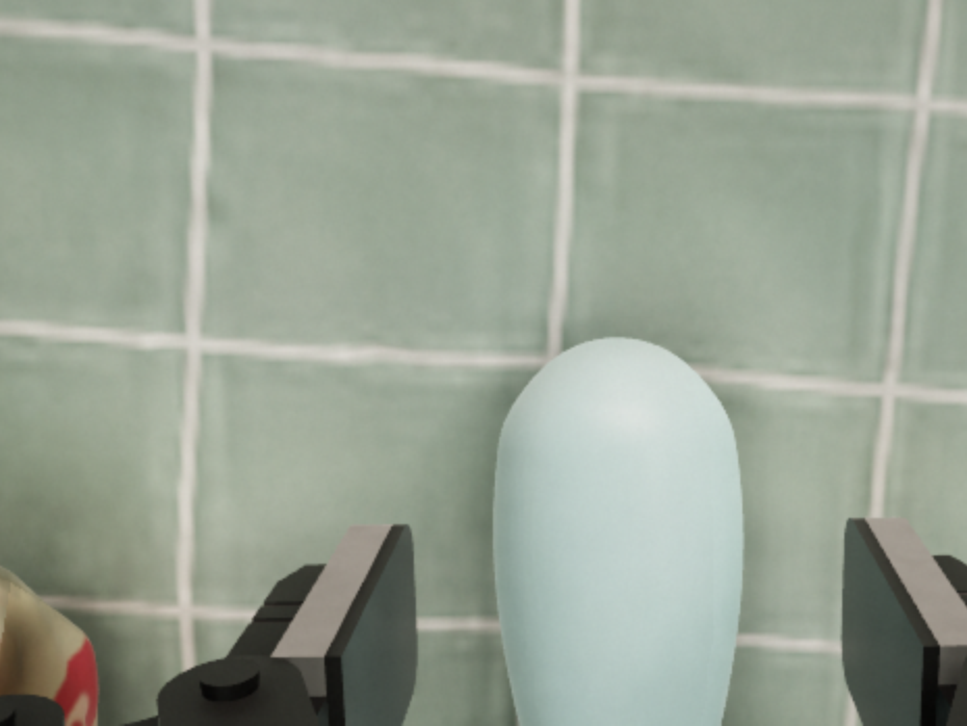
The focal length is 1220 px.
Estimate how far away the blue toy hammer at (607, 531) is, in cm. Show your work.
Actual size ≈ 3.0 cm
Edges: (492, 531), (741, 531)
Apparent size = 741 - 492 = 249 px
Distance = focal length × actual size / apparent size = 1220 × 3.0 / 249 = 14.7 cm
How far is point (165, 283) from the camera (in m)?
0.161
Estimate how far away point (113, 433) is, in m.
0.164
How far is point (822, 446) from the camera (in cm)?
17.1
